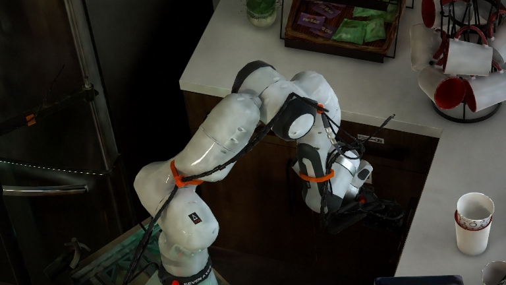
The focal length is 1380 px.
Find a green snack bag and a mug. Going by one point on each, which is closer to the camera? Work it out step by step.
Green snack bag: pixel (347, 31), depth ≈ 381.0 cm
Mug: pixel (480, 56), depth ≈ 338.8 cm
Comparison: 338.8 < 381.0
Answer: mug
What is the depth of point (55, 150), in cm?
379.1
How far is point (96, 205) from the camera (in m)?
3.941
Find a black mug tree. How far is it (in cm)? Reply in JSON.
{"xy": [472, 30], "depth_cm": 358.2}
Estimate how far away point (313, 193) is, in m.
3.321
